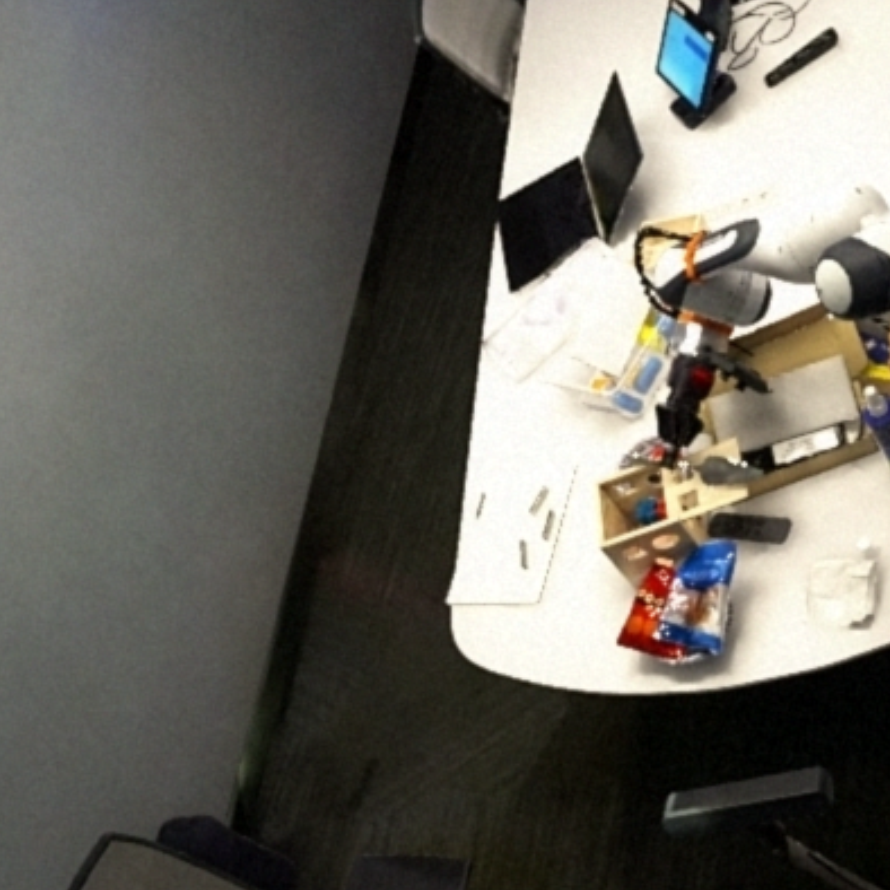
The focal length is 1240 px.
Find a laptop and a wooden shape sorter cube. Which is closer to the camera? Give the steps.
Laptop: at (550, 220), depth ~ 278.6 cm
Wooden shape sorter cube: at (626, 545), depth ~ 199.1 cm
Depths: 199.1 < 278.6
Closer to the camera: wooden shape sorter cube
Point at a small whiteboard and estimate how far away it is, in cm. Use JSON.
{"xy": [504, 504], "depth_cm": 236.8}
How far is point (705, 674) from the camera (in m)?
1.930
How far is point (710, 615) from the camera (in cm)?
189.8
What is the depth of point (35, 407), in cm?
301.4
